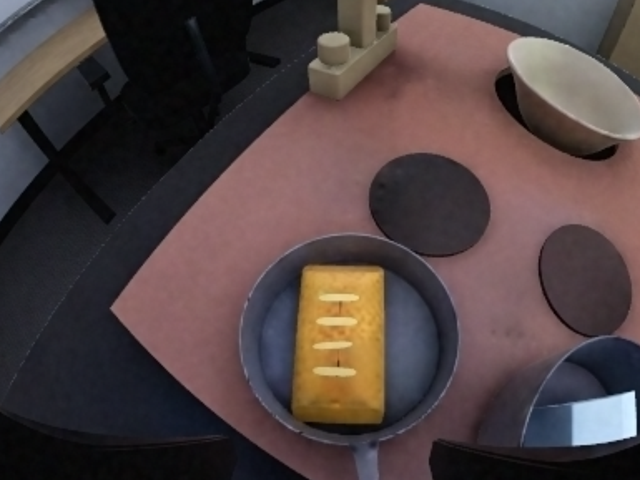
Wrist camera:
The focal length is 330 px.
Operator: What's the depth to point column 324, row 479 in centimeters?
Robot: 16
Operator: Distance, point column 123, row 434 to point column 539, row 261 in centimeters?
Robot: 36
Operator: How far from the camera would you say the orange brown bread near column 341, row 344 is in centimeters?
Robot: 17
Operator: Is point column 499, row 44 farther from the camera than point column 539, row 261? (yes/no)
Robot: yes
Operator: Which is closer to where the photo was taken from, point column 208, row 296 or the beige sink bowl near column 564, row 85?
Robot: point column 208, row 296
